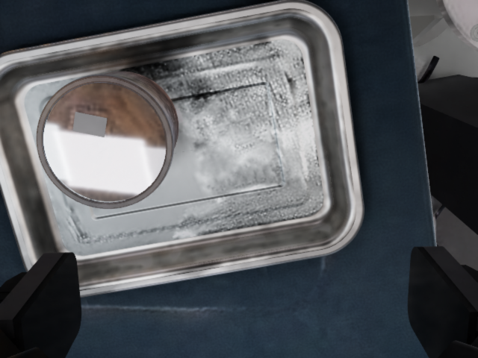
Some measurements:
Question: Measured only along the gripper's pointing direction, how far away from the fingertips is the spot at (290, 241) (meters)? A rough figure will do.
Answer: About 0.25 m

Question: What direction, left or right, puts the gripper in line with the spot at (170, 96)?
Answer: Left

Question: Before grasping the spot at (66, 50), what lateral and vertical alignment move is needed (meters)? A rough figure will do.
Answer: Left by 0.12 m, then up by 0.05 m

Question: Sideways, where's the spot at (290, 241) compared to the fingertips (meters)? A rough figure will do.
Answer: Right by 0.04 m

Question: Would the hand remain short of the spot at (66, 50) following a 0.39 m forward move along its axis? Write 1 for yes and 0 for no.
Answer: 0

